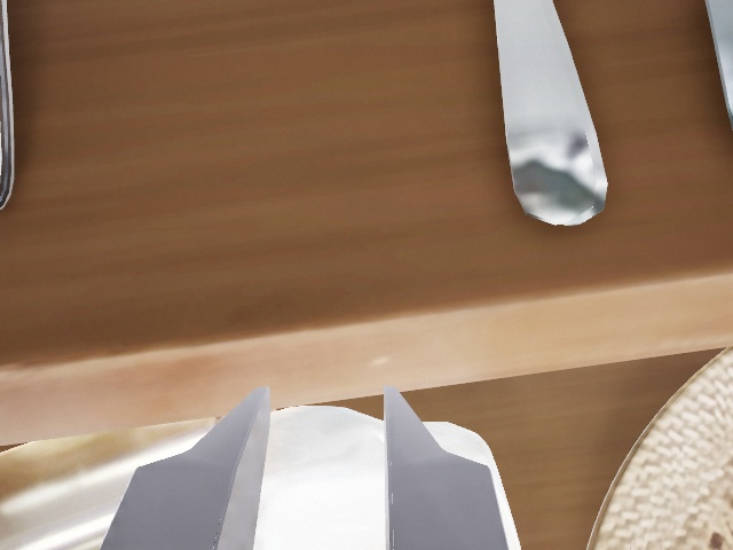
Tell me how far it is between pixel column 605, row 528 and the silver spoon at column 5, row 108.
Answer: 34.1 cm
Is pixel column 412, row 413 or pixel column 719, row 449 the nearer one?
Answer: pixel column 412, row 413
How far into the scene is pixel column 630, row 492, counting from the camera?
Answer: 42.2 cm
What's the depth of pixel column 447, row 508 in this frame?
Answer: 9.2 cm
